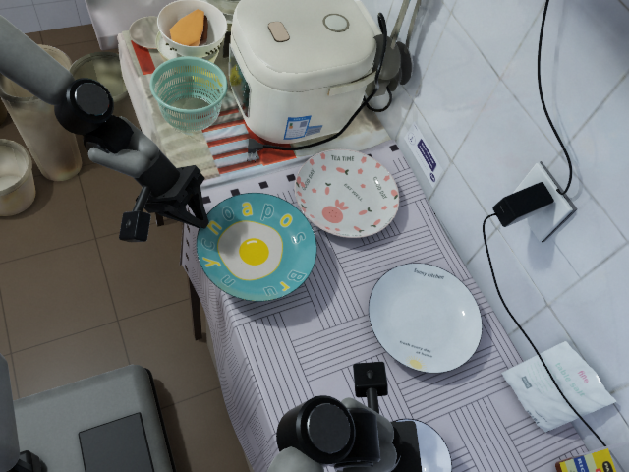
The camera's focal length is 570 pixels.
How far away from the viewer does the white pink bunny plate @ (352,193) sit?
a: 68.9 centimeters b: 108.5 centimeters
b

How far from the camera would you say the teal fried egg plate @ (251,244) is?
a: 54.7 centimeters b: 290.3 centimeters c: 95.4 centimeters d: 166.4 centimeters
c

How far is the power cord @ (257,147) from the green plastic colander basket @ (176,62)?
a: 91.8 centimeters b: 22.6 centimeters c: 45.6 centimeters d: 11.2 centimeters
b

Tell me if the hanging utensils @ (401,57) is nearer to the camera than 76 centimeters.
a: No b: Yes
a

What's farther from the viewpoint: pixel (196,446) or pixel (241,5)?
a: pixel (241,5) b: pixel (196,446)
b

